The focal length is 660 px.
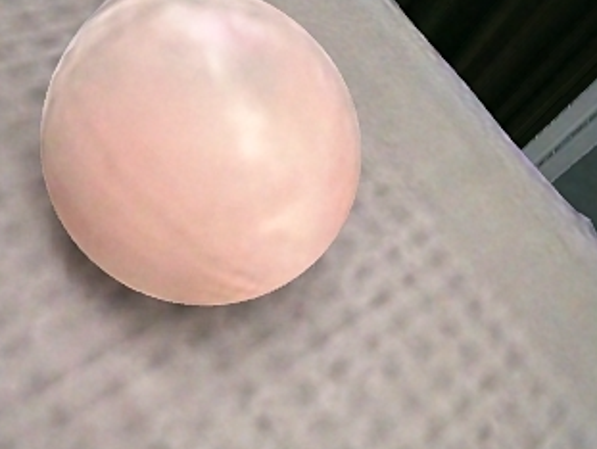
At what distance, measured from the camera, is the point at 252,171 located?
0.106m

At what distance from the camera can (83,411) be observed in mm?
131

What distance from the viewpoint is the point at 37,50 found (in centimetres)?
16.8

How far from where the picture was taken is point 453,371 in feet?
0.546

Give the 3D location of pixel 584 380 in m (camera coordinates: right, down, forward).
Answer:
(0.077, 0.042, 0.180)

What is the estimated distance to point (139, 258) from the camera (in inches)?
4.41

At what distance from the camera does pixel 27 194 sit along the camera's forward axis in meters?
0.148

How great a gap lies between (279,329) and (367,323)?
2.3 centimetres

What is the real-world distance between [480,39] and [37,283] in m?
0.536

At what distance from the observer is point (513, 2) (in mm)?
556

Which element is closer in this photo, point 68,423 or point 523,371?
point 68,423

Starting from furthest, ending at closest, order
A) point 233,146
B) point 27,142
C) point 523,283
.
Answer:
point 523,283
point 27,142
point 233,146

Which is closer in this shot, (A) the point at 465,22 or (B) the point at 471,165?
(B) the point at 471,165

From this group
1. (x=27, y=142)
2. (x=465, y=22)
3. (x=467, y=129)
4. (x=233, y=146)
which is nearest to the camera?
(x=233, y=146)

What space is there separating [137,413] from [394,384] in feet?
0.197

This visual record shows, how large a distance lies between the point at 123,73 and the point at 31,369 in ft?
0.207

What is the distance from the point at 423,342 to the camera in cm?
16.7

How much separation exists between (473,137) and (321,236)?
0.111 m

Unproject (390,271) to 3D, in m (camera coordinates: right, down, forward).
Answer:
(0.024, 0.012, 0.175)

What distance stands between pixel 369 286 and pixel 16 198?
3.42 inches

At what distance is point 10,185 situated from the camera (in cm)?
14.8

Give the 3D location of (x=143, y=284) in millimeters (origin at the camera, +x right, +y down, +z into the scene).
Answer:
(-28, 11, 119)

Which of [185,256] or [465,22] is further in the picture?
[465,22]
